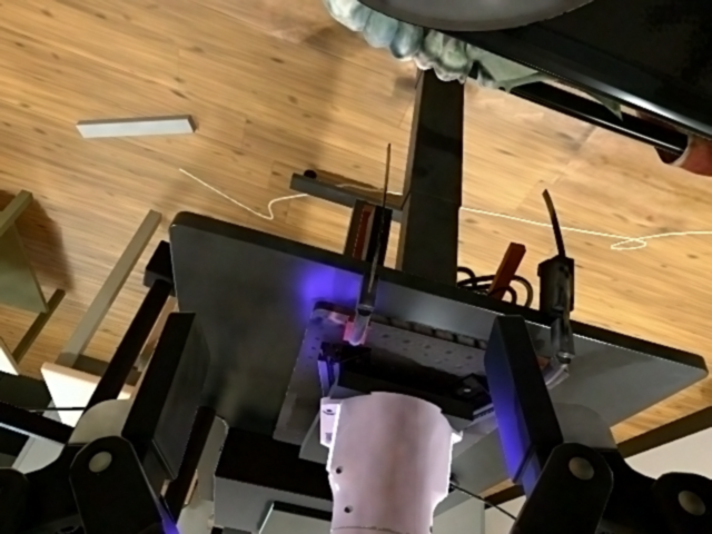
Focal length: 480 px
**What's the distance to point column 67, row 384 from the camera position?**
It's 159 centimetres away.

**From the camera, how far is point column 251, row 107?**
It's roughly 156 centimetres from the lens.

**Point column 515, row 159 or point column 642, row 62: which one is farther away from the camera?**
Point column 515, row 159 is farther.

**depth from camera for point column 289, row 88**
The camera is 149 centimetres from point column 289, row 88.

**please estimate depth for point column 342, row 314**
Roughly 52 centimetres.

